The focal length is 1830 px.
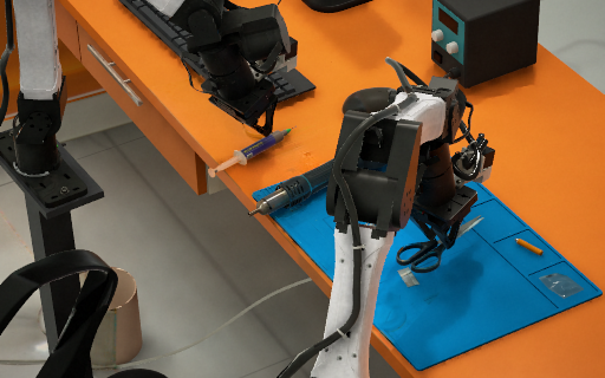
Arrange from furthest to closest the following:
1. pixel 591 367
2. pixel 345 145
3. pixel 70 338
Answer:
pixel 70 338
pixel 591 367
pixel 345 145

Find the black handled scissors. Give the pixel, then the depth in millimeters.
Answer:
[430,251], 2521 millimeters

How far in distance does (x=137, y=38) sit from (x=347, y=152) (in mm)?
999

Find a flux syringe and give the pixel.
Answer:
(249, 151)

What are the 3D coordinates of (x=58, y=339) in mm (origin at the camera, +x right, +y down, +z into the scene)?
(-376, 232, 2828)

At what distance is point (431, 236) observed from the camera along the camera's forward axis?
2.544 m

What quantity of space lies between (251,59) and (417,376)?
0.524 meters

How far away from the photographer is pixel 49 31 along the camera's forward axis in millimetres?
2581

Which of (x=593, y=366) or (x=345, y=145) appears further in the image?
(x=593, y=366)

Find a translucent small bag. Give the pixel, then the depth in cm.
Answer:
[565,288], 251.1 cm

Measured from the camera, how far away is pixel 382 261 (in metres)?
2.146

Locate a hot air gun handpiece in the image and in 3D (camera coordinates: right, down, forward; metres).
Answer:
[298, 187], at (-0.006, -0.003, 2.660)

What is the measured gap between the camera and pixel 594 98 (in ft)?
9.451

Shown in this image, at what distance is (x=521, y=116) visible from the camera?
112.13 inches

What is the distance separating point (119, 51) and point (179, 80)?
137 millimetres

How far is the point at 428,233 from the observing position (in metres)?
2.533

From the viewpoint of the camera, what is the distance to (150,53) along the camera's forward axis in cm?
301.8

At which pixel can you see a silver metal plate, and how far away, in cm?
(407, 275), 254.8 cm

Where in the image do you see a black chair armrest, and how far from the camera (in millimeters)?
[83,326], 2795 millimeters

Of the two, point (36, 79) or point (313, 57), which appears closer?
point (36, 79)

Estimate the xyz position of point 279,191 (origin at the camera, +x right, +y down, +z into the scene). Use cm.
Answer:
(-3.3, 0.4, 265.5)

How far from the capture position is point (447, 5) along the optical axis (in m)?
2.859

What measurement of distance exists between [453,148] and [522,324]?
41.3 centimetres
